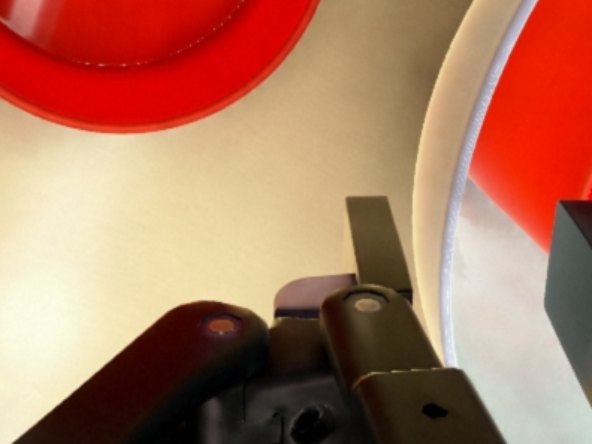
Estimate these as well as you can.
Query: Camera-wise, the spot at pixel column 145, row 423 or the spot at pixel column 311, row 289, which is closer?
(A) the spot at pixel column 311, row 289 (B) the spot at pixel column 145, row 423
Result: B
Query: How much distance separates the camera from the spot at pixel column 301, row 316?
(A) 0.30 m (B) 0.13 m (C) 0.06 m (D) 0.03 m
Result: B
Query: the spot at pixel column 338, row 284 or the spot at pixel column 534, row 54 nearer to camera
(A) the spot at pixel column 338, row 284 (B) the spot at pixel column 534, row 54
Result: A
